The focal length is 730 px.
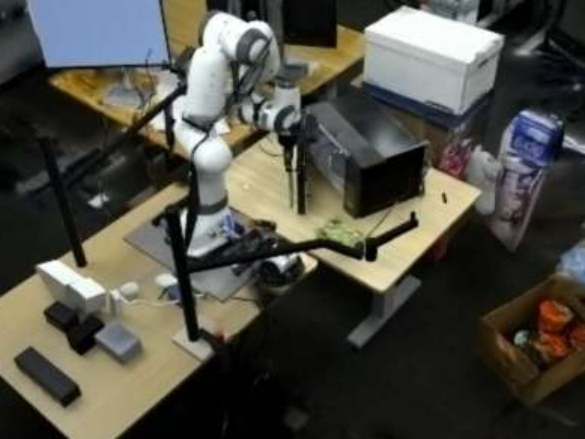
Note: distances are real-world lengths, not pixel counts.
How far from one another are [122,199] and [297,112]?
1749 mm

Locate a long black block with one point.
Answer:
(42, 369)

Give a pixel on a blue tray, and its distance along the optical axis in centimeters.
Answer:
(444,119), 309.0 centimeters

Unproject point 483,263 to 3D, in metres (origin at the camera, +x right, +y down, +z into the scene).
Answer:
(0.918, 0.213, 3.495)

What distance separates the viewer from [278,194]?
9.431 feet

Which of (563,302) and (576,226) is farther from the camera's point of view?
(576,226)

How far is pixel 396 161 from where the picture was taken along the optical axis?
2.64 metres

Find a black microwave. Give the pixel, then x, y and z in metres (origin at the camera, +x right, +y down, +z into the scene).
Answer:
[375, 133], at (0.309, -0.323, 2.723)

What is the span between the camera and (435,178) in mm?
2924

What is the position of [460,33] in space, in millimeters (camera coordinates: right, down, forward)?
(713, -786, 3100)

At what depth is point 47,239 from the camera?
3676 millimetres

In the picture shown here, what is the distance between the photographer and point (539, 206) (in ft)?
12.45

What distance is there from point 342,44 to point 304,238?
1.28 metres

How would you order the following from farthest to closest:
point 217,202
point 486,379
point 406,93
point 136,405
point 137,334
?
point 406,93 > point 486,379 > point 217,202 > point 137,334 > point 136,405

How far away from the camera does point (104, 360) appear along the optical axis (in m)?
2.08

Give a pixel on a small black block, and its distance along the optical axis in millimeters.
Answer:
[62, 317], 2124 millimeters

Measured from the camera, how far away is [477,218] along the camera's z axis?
373.4 centimetres

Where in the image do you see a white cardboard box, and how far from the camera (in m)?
(462, 92), 3.010 m

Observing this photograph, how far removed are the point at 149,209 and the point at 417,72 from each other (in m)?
1.30

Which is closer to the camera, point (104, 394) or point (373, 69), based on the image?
point (104, 394)

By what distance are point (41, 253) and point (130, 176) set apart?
0.69 metres

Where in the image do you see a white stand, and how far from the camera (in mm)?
(72,286), 2103 mm

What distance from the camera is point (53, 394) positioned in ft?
6.39
